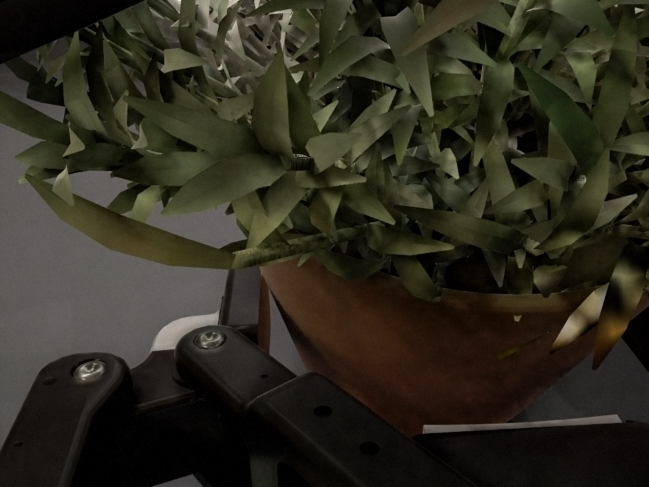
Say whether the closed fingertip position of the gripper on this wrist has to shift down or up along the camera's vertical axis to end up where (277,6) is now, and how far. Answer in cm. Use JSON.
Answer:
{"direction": "up", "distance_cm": 2.9}

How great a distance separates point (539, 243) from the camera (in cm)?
7.7

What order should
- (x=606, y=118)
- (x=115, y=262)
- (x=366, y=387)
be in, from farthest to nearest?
(x=115, y=262) > (x=366, y=387) > (x=606, y=118)

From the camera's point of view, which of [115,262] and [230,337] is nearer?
[230,337]

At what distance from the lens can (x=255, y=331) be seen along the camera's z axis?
0.124m

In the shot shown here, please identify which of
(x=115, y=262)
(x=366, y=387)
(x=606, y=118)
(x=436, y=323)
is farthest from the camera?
(x=115, y=262)

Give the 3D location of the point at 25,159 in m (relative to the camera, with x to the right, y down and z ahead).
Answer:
(-0.028, -0.008, 0.066)

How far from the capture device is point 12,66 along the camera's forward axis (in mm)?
90

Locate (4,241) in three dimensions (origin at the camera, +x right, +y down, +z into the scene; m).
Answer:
(-0.092, 0.000, 0.205)

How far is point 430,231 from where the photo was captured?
0.089 meters

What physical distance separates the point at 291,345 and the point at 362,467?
100 mm

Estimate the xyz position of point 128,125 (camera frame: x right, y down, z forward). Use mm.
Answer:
(-24, -14, 87)

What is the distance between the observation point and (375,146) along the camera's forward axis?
0.088 meters

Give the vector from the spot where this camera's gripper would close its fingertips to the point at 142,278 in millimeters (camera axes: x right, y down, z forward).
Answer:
(-75, 8, 24)

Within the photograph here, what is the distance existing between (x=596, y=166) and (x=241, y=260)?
0.110 feet

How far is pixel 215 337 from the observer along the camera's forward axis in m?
0.116

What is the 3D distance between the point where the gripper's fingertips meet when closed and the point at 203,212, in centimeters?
7.2

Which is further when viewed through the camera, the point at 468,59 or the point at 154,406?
the point at 154,406

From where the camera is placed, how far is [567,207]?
0.261 ft

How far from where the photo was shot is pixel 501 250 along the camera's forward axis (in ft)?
0.252

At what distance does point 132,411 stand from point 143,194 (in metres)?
0.050

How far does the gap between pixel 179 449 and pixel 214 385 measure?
0.017 metres

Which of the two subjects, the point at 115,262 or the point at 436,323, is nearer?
the point at 436,323

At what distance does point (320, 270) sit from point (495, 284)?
26mm

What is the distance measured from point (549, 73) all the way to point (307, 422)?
5.2 centimetres

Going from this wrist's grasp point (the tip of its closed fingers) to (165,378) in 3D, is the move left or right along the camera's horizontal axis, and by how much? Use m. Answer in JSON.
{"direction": "left", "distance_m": 0.051}

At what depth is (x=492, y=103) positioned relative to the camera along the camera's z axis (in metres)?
0.073
